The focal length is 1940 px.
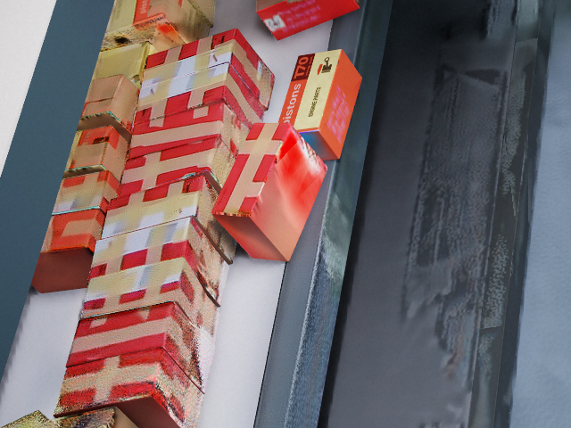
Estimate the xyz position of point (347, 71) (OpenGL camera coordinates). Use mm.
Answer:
(73, 167, -2268)

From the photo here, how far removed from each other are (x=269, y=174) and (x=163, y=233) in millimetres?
137

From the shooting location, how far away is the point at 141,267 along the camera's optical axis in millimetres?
2137

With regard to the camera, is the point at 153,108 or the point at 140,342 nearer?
the point at 140,342

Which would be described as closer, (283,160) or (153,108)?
(283,160)

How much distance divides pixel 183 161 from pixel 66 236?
6.75 inches

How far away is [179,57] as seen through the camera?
7.671ft

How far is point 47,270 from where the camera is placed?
2300 mm

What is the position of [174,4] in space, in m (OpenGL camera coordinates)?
(-0.139, 0.264, -2.429)

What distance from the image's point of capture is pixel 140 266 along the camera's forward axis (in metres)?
2.139

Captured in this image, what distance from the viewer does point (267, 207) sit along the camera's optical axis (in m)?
2.136

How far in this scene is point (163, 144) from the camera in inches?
88.83

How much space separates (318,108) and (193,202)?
187 mm

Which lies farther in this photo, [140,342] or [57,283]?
[57,283]

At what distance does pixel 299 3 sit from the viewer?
2370 mm

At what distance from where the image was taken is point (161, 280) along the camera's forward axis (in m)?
2.111

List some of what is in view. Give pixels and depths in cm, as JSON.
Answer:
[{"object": "patterned box", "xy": [159, 285], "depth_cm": 210.9}]

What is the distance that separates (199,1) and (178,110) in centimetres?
25.3
